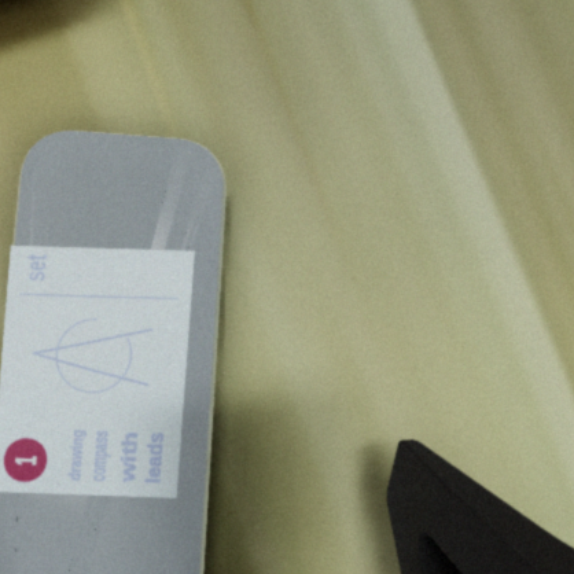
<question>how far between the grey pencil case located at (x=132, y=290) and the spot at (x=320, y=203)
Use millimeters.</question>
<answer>approximately 52 mm</answer>
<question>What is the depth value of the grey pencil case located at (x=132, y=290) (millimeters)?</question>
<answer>approximately 123 mm</answer>
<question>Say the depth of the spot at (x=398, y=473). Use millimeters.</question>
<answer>approximately 110 mm</answer>
